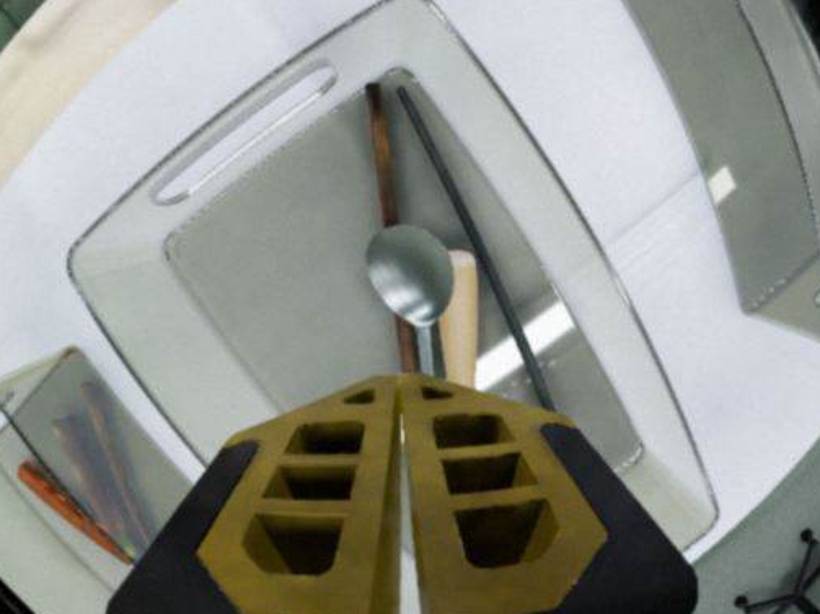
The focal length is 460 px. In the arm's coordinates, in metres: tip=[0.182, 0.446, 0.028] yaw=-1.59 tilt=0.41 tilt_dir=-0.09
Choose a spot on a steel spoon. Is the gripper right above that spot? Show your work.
Steel spoon: at (406, 271)
Where the gripper would land: (390, 297)
Offset right in the picture ≈ 0.008 m
Offset up in the picture ≈ 0.012 m
Picture right, in the arm's axes = (cos(yaw), sin(yaw)) = (cos(-1.59), sin(-1.59)) = (-0.019, -1.000)
Picture up, in the arm's axes = (-sin(yaw), cos(yaw)) = (1.000, -0.019)
Move = offset right × picture right + offset up × picture up = 0.008 × (-0.019, -1.000) + 0.012 × (1.000, -0.019) = (0.012, -0.008) m
Goal = tip + move = (0.182, 0.446) + (0.012, -0.008) = (0.194, 0.438) m
Distance to move = √(0.012² + (-0.008)²) = 0.014 m
Lined up (within 0.02 m)? 0.014 < 0.02, so yes
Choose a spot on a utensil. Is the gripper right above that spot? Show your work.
Utensil: at (458, 320)
Where the gripper would land: (390, 297)
Offset right in the picture ≈ 0.028 m
Offset up in the picture ≈ -0.010 m
Picture right, in the arm's axes = (cos(yaw), sin(yaw)) = (cos(-1.59), sin(-1.59)) = (-0.019, -1.000)
Picture up, in the arm's axes = (-sin(yaw), cos(yaw)) = (1.000, -0.019)
Move = offset right × picture right + offset up × picture up = 0.028 × (-0.019, -1.000) + (-0.010) × (1.000, -0.019) = (-0.011, -0.028) m
Goal = tip + move = (0.182, 0.446) + (-0.011, -0.028) = (0.171, 0.418) m
Distance to move = √((-0.011)² + (-0.028)²) = 0.030 m
Lined up (within 0.02 m)? 0.030 ≥ 0.02, so no
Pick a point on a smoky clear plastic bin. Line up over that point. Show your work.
Smoky clear plastic bin: at (758, 61)
Where the gripper would land: (390, 297)
Offset right in the picture ≈ 0.154 m
Offset up in the picture ≈ 0.093 m
Picture right, in the arm's axes = (cos(yaw), sin(yaw)) = (cos(-1.59), sin(-1.59)) = (-0.019, -1.000)
Picture up, in the arm's axes = (-sin(yaw), cos(yaw)) = (1.000, -0.019)
Move = offset right × picture right + offset up × picture up = 0.154 × (-0.019, -1.000) + 0.093 × (1.000, -0.019) = (0.090, -0.156) m
Goal = tip + move = (0.182, 0.446) + (0.090, -0.156) = (0.272, 0.290) m
Distance to move = √(0.090² + (-0.156)²) = 0.180 m
Lined up to begin with (within 0.02 m)? 0.180 ≥ 0.02, so no
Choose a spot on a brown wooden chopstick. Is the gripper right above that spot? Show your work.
Brown wooden chopstick: at (387, 176)
Where the gripper would land: (390, 297)
Offset right in the picture ≈ 0.002 m
Offset up in the picture ≈ 0.053 m
Picture right, in the arm's axes = (cos(yaw), sin(yaw)) = (cos(-1.59), sin(-1.59)) = (-0.019, -1.000)
Picture up, in the arm's axes = (-sin(yaw), cos(yaw)) = (1.000, -0.019)
Move = offset right × picture right + offset up × picture up = 0.002 × (-0.019, -1.000) + 0.053 × (1.000, -0.019) = (0.053, -0.003) m
Goal = tip + move = (0.182, 0.446) + (0.053, -0.003) = (0.235, 0.443) m
Distance to move = √(0.053² + (-0.003)²) = 0.053 m
Lined up (within 0.02 m)? 0.053 ≥ 0.02, so no
